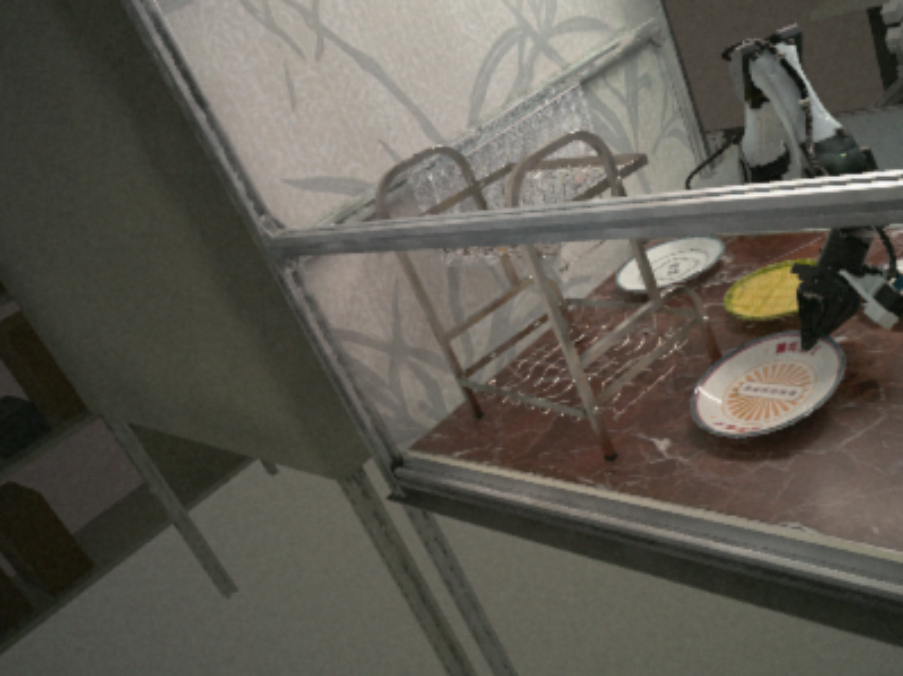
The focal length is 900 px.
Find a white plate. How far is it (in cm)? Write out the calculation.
Pixel: (757, 385)
Opposite edges: (694, 421), (841, 347)
Size in pixels = sqrt((841 - 694)^2 + (421 - 347)^2) = 165 px
Physical size ≈ 20.5 cm
Depth = focal length * physical size / size in pixels = 900 * 20.5 / 165 = 111.8 cm
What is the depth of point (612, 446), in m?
1.170
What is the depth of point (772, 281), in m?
1.444
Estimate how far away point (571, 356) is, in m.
1.106
